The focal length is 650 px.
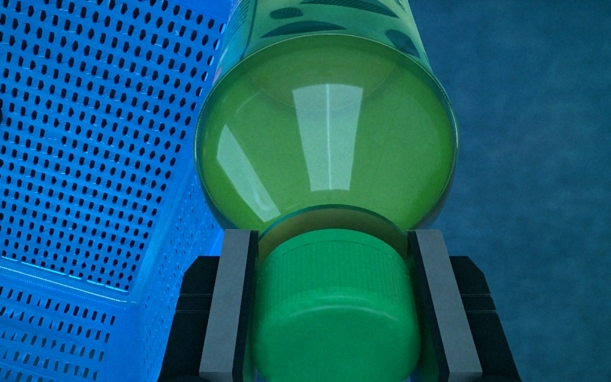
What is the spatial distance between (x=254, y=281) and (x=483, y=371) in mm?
42

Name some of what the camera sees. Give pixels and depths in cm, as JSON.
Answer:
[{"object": "blue basket", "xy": [130, 326], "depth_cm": 52.8}]

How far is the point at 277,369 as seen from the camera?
115mm

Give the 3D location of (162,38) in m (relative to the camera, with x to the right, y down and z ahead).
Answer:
(-0.091, -0.097, 0.415)

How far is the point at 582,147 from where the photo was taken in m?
0.473

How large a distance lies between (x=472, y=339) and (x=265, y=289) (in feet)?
0.118

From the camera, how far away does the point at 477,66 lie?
43.5 cm

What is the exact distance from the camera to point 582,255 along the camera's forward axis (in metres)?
0.530

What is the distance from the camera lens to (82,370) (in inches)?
19.52

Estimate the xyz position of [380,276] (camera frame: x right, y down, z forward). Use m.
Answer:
(0.013, 0.015, 0.111)

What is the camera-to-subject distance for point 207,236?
0.403m

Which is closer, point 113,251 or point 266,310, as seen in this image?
point 266,310

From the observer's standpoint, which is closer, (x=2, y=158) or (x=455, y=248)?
(x=2, y=158)

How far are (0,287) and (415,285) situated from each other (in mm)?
504

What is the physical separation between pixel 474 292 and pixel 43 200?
1.404 ft

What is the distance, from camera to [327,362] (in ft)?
0.372

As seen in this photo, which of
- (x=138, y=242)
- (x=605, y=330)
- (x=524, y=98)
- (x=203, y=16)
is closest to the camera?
(x=203, y=16)

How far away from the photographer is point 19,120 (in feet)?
1.460
